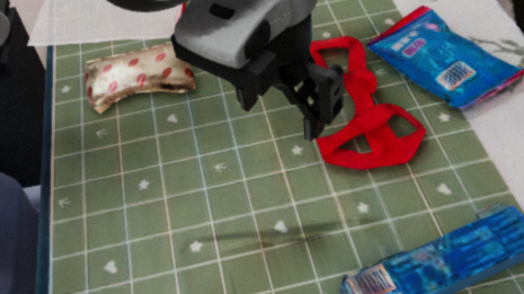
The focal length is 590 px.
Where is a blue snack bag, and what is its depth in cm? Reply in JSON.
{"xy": [433, 64], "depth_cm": 79.7}
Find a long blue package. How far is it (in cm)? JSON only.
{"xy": [505, 231], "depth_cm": 61.8}
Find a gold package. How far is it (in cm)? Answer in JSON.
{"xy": [121, 78], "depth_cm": 84.6}
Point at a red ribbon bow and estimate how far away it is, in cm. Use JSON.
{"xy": [400, 149], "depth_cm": 73.1}
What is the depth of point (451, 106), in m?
0.79
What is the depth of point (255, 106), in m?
0.81
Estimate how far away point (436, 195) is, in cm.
69.7
